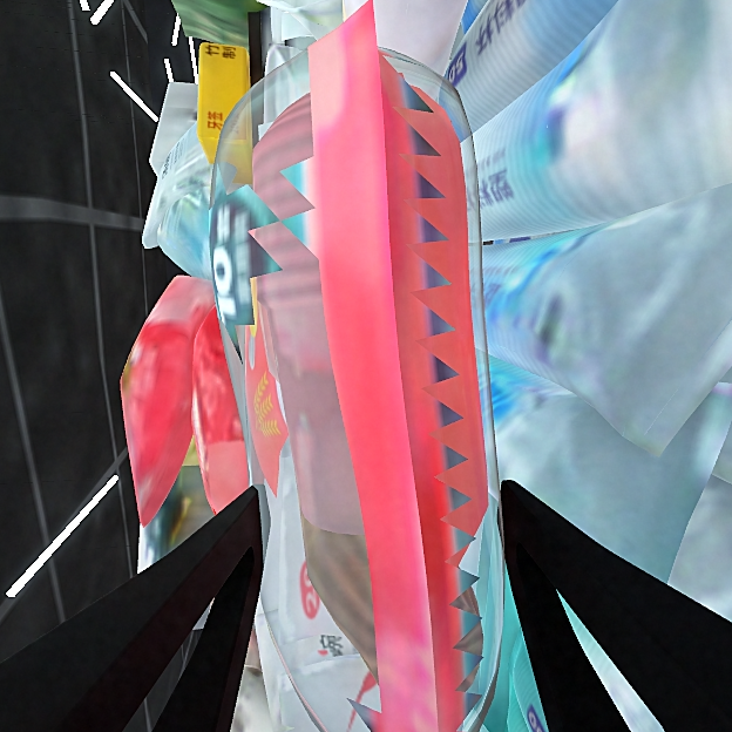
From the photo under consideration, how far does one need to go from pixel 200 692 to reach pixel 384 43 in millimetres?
278

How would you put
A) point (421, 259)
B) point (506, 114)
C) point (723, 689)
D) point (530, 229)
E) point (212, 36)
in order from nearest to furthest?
point (723, 689) < point (421, 259) < point (506, 114) < point (530, 229) < point (212, 36)

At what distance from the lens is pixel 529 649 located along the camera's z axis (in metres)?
0.09

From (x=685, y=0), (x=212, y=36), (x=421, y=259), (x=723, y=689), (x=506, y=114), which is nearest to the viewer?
(x=723, y=689)

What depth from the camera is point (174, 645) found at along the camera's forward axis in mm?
63

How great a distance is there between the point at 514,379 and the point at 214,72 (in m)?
0.58

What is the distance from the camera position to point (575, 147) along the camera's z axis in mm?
147

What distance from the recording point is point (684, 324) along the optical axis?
12.9 centimetres

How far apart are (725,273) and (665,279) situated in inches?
0.57

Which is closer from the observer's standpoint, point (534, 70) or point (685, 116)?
point (685, 116)

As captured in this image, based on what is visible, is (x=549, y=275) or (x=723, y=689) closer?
(x=723, y=689)

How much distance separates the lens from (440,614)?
82mm

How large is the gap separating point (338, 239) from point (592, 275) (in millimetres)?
115

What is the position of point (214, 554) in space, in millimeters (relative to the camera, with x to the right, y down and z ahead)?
(-27, 34, 76)

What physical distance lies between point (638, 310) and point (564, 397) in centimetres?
5.9

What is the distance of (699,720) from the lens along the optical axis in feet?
0.14

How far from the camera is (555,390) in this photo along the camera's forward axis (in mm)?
198

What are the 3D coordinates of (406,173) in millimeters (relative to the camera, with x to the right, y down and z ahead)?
(7, -33, 69)

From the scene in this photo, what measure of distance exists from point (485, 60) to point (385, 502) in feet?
0.83

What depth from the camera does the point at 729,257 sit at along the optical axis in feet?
0.39

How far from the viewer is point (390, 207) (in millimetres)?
65

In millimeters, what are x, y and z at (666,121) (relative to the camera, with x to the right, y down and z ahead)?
(100, -82, 132)

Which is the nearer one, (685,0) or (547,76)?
(685,0)
